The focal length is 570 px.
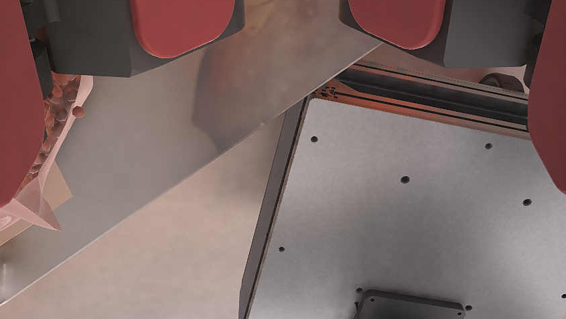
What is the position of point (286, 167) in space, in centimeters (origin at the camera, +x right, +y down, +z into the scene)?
(0.5, 1.1, 83.2)

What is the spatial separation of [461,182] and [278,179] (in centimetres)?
26.6

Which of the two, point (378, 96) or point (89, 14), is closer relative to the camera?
point (89, 14)

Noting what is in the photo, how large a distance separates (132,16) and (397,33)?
0.192ft

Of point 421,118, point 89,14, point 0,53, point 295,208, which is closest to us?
point 0,53

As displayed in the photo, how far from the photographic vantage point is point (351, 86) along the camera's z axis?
88.3cm

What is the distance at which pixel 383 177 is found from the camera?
0.810 m

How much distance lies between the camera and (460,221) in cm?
85.5

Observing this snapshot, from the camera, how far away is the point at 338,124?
2.505 feet

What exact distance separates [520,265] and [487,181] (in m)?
0.178

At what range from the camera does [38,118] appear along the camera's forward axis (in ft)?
0.298

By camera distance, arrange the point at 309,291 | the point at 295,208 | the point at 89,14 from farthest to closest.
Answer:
1. the point at 309,291
2. the point at 295,208
3. the point at 89,14

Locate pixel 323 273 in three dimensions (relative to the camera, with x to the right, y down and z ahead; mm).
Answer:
(63, 180, 902)

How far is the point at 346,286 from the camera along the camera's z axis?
3.011 ft

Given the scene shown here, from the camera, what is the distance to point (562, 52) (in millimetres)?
83

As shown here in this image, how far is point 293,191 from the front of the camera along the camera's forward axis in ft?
2.685

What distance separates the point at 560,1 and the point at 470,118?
75.3 cm

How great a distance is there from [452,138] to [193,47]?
697mm

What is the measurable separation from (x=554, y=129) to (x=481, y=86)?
903 mm

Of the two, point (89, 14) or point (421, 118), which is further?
point (421, 118)

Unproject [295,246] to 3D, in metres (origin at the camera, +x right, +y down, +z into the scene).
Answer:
(0.018, 0.132, 0.872)

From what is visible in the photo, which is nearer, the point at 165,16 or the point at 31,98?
the point at 31,98

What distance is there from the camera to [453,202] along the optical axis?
83.6 cm
